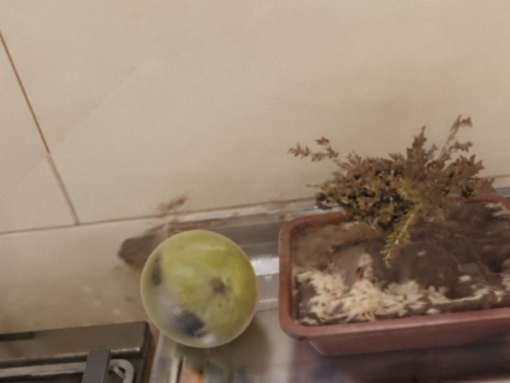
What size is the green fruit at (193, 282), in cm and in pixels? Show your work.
Physical size ~ 11.0 cm
Opposite edges: (157, 246), (242, 331)
Size in pixels = sqrt((242 - 157)**2 + (331 - 246)**2) = 120 px
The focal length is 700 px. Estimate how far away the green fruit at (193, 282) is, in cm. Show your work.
Depth = focal length * physical size / size in pixels = 700 * 11.0 / 120 = 64.2 cm
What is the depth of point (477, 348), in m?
0.604
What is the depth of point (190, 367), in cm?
63.4
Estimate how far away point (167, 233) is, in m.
0.750
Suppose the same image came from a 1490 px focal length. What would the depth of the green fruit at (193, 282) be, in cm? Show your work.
Depth = focal length * physical size / size in pixels = 1490 * 11.0 / 120 = 136.6 cm
